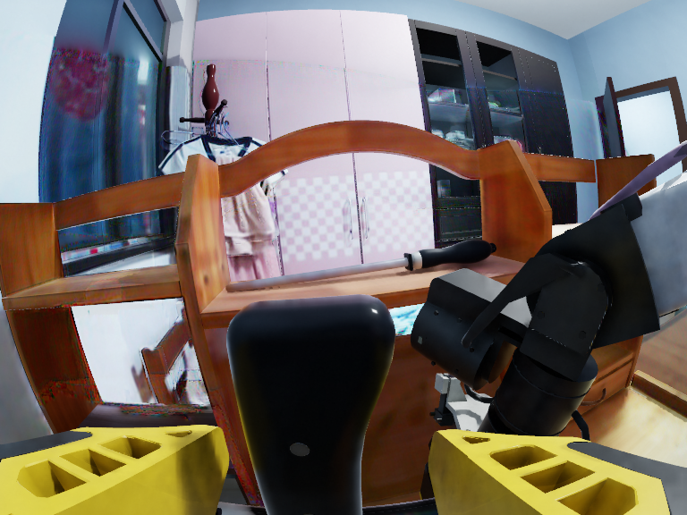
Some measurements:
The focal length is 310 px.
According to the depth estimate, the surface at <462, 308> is 19 cm from the camera.
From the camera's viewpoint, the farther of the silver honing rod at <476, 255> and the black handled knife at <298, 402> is the silver honing rod.
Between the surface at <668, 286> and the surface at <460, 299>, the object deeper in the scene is the surface at <460, 299>.
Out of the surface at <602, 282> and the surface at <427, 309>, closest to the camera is the surface at <602, 282>.
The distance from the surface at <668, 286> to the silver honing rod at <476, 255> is 25 cm.
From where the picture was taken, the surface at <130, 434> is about 5 cm away.
